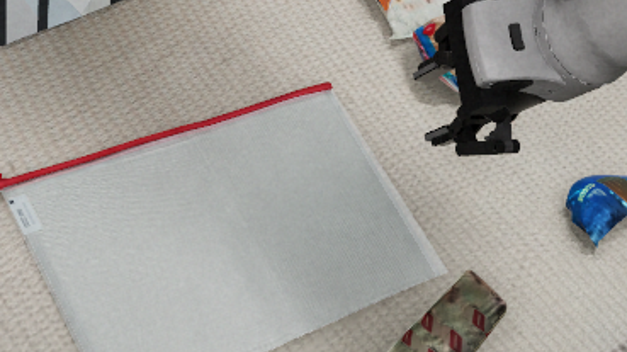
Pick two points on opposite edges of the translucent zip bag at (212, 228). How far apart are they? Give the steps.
Real size ~ 32.8 cm
Endpoints: (52, 297), (376, 158)
Size in the image = sqrt((376 - 52)**2 + (297 - 158)**2) = 353 px
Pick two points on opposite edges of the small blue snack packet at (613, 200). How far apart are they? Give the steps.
Real size ~ 5.2 cm
Endpoints: (595, 175), (625, 217)
Size in the image = sqrt((625 - 595)**2 + (217 - 175)**2) = 52 px
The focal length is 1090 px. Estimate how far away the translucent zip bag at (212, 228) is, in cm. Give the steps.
Depth = focal length * real size / size in the image = 1090 * 32.8 / 353 = 101.3 cm
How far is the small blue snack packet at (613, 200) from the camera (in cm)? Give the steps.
Depth = focal length * real size / size in the image = 1090 * 5.2 / 52 = 109.0 cm
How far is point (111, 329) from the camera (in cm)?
89.6
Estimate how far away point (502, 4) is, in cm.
82.2
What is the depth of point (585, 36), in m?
0.789
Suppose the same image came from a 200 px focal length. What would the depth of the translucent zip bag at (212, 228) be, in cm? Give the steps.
Depth = focal length * real size / size in the image = 200 * 32.8 / 353 = 18.6 cm
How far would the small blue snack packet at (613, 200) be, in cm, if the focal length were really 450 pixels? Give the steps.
Depth = focal length * real size / size in the image = 450 * 5.2 / 52 = 45.0 cm
